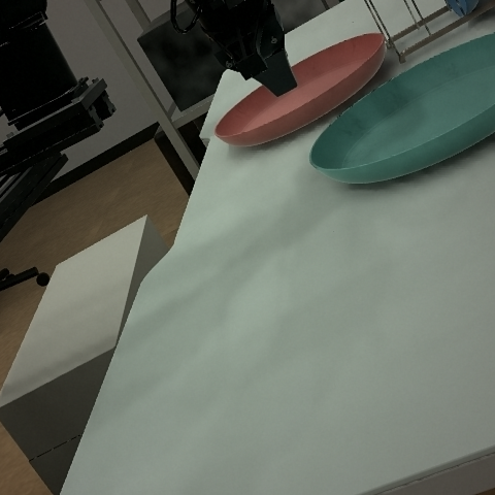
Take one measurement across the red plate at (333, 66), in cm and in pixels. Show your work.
Physical span ~ 18.5 cm
Edge pixels: (223, 141), (385, 43)
Span in the image = sqrt((385 - 223)**2 + (141 - 43)**2) = 189 px
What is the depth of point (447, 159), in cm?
66.9
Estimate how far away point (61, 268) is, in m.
1.931
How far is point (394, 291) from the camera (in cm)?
54.2
